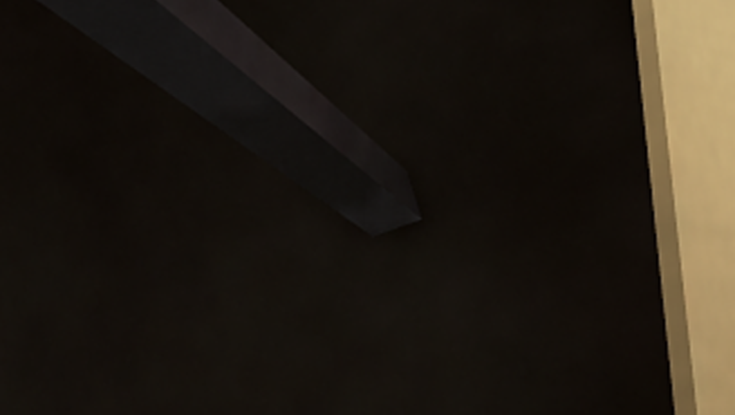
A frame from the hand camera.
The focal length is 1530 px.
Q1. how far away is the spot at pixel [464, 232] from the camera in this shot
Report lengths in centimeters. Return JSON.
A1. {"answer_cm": 122}

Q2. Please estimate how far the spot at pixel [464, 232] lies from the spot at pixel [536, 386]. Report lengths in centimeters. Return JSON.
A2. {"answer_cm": 14}

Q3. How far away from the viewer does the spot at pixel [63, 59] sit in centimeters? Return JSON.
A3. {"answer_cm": 136}

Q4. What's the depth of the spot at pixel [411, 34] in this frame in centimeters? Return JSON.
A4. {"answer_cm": 127}

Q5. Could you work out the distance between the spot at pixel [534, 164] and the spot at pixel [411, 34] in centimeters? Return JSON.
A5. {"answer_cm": 16}

